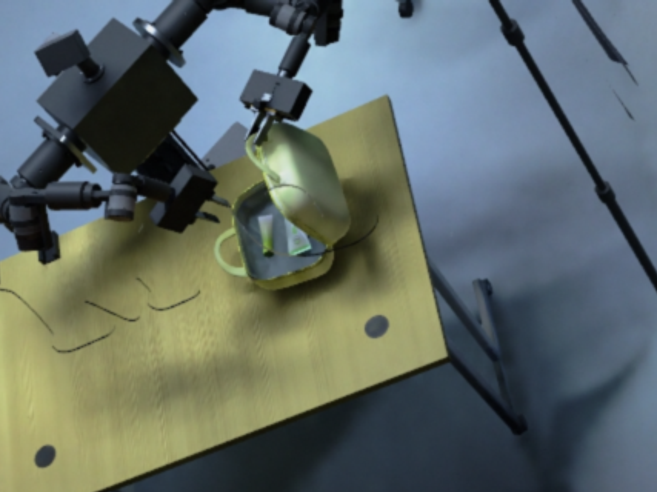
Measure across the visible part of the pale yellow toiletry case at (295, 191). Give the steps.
Actual size ≈ 39.0 cm
Edge pixels: (266, 288), (313, 134)
Size in pixels = √((313 - 266)² + (288 - 134)²) = 161 px
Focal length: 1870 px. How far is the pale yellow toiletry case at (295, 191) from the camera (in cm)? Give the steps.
Distance = focal length × actual size / size in pixels = 1870 × 39.0 / 161 = 453.0 cm
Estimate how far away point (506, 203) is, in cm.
534.0
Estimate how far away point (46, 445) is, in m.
4.64
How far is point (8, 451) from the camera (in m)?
4.68
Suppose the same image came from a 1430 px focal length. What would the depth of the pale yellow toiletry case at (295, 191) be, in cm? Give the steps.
Distance = focal length × actual size / size in pixels = 1430 × 39.0 / 161 = 346.4 cm
